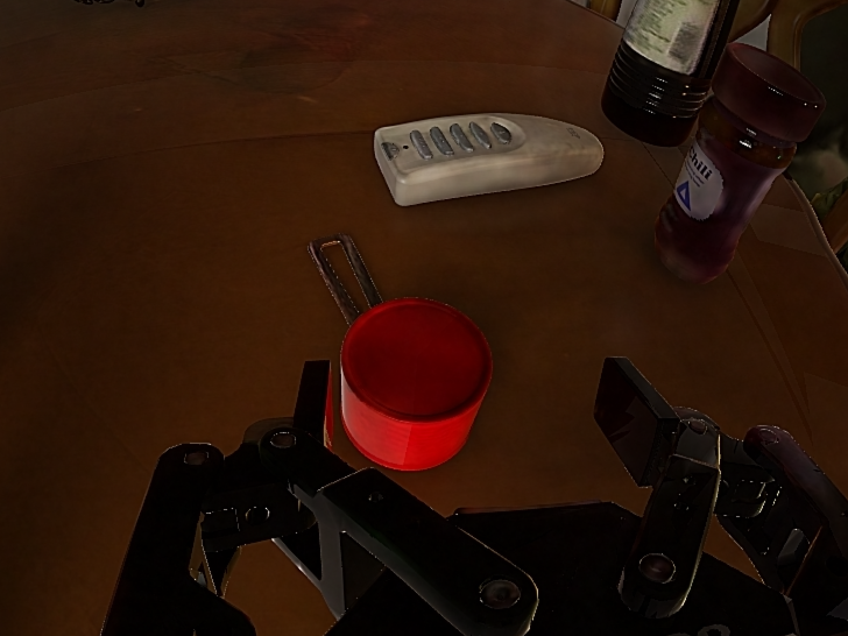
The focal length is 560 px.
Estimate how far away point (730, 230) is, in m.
0.22
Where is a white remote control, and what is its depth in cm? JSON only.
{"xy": [430, 143], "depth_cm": 27.0}
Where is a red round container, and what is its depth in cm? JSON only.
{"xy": [424, 400], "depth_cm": 17.2}
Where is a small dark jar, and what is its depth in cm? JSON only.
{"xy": [690, 245], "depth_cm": 23.7}
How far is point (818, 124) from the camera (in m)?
1.30
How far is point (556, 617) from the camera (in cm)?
7.5
